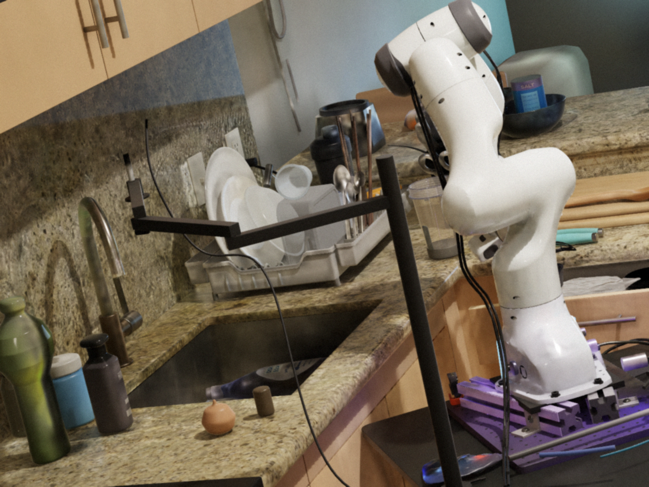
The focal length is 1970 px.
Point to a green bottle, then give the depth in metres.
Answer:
(35, 354), 3.288 metres

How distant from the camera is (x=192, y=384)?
3.94 m

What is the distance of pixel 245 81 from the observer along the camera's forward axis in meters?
4.68

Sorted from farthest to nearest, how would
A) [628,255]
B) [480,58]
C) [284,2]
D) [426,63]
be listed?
[284,2]
[628,255]
[480,58]
[426,63]

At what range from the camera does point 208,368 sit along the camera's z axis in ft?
13.17

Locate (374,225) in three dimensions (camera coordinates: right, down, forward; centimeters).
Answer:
(10.6, -3.8, 414.3)

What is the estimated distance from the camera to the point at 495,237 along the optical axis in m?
3.77

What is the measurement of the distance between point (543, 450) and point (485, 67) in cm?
78.1

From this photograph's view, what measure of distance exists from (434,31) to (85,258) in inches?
34.55

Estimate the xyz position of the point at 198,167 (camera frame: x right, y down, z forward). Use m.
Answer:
(-0.278, -0.169, 4.345)

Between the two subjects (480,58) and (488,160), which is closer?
(488,160)

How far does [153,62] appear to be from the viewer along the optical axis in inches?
165.86

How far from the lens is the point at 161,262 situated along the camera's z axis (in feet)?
13.61

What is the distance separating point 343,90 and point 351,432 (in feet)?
6.28

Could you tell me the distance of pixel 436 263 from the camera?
4.06 metres

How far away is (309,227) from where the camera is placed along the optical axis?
2990 mm

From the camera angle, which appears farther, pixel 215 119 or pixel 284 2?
pixel 284 2

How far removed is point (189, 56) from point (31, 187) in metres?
0.79

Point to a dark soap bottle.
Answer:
[117, 410]
